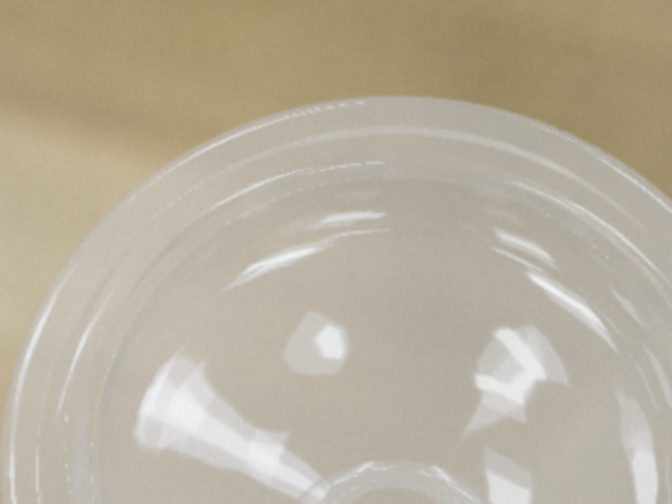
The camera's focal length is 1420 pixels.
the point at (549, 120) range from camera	16.8 centimetres.
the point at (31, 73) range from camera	16.9 centimetres.
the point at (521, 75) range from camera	16.6 centimetres.
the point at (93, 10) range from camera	16.7 centimetres.
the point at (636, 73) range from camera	16.6 centimetres.
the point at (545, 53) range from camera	16.6 centimetres.
